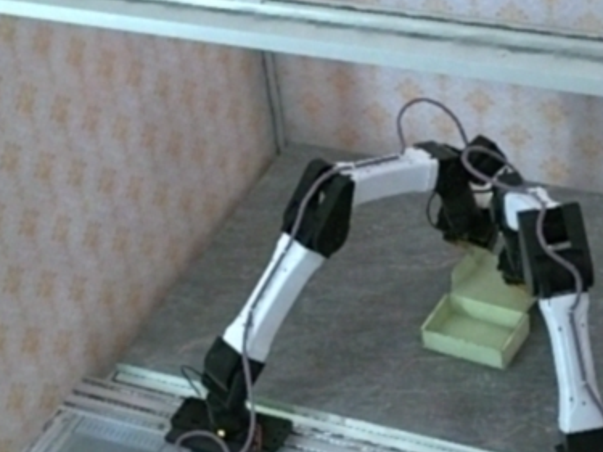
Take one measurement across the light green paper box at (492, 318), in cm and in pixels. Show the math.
Physical size ~ 15.7 cm
Endpoints: (448, 294), (525, 337)
Size in pixels = sqrt((525 - 448)**2 + (337 - 294)**2) = 88 px
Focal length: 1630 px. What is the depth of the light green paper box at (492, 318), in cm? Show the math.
Depth = focal length * physical size / size in pixels = 1630 * 15.7 / 88 = 290.8 cm
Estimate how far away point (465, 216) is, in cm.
272.9
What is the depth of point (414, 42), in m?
1.695
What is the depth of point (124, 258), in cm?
287.1
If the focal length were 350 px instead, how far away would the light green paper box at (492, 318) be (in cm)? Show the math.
Depth = focal length * physical size / size in pixels = 350 * 15.7 / 88 = 62.4 cm
